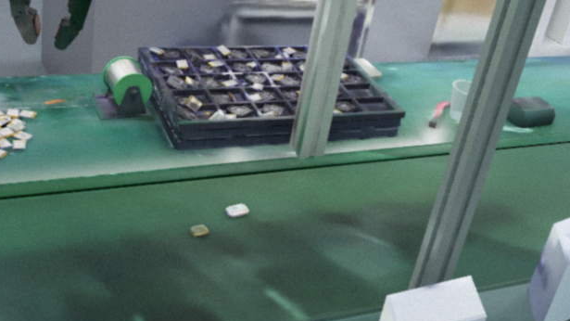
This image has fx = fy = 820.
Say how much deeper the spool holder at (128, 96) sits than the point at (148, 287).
around 340 mm
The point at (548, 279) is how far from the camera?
around 1134 mm
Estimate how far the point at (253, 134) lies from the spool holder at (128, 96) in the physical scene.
around 230 mm
